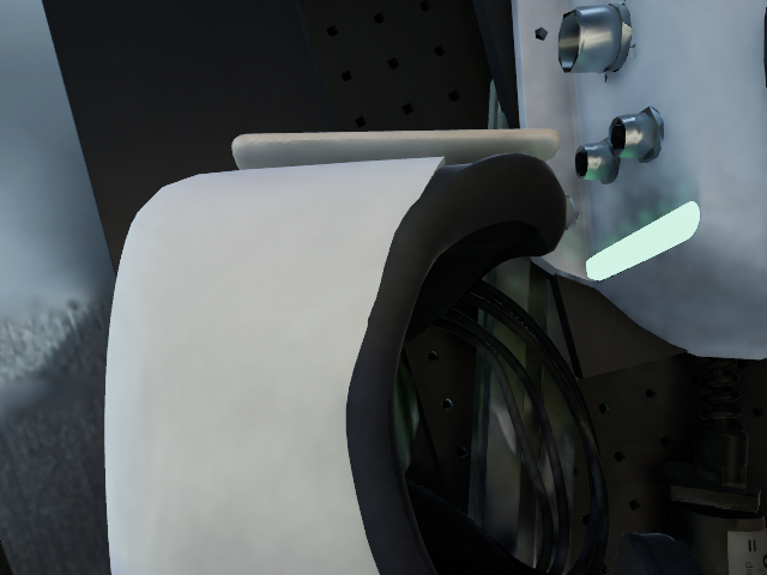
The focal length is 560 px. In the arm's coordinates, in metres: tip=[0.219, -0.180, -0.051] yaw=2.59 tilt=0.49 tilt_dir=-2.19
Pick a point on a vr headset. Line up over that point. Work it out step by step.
Vr headset: at (257, 266)
Going straight down, the gripper lands at: (334, 441)
Error right in the picture ≈ -0.020 m
Error up in the picture ≈ 0.044 m
Picture right, in the arm's axes = (cos(yaw), sin(yaw)) = (cos(2.59), sin(2.59)) = (-0.852, 0.524)
Picture up, in the arm's axes = (-sin(yaw), cos(yaw)) = (-0.524, -0.852)
Move = error right × picture right + error up × picture up = -0.020 × (-0.852, 0.524) + 0.044 × (-0.524, -0.852) = (-0.006, -0.048) m
Target = tip + move = (0.219, -0.180) + (-0.006, -0.048) = (0.213, -0.228) m
Distance to move = √((-0.006)² + (-0.048)²) = 0.048 m
Lined up before moving (within 0.02 m)? 0.048 ≥ 0.02, so no
